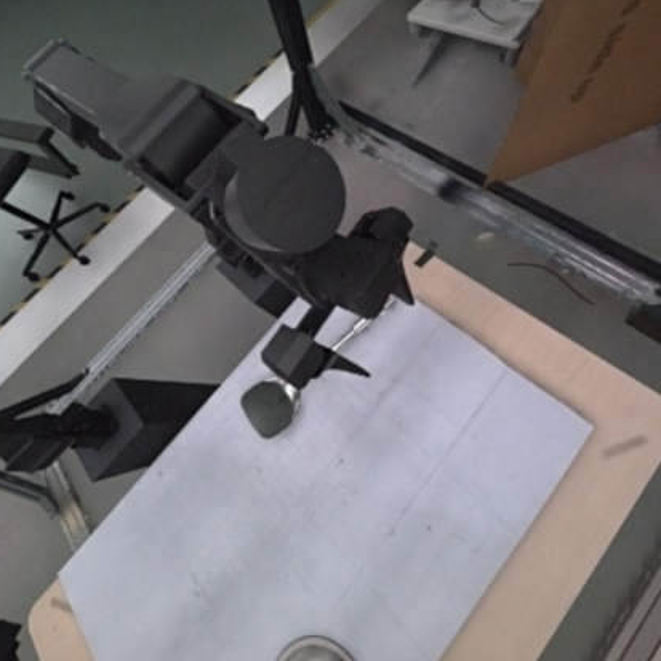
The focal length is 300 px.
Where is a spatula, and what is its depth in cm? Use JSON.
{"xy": [271, 410], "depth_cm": 52.9}
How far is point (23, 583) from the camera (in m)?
1.185
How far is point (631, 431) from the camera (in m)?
0.447
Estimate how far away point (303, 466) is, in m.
0.507
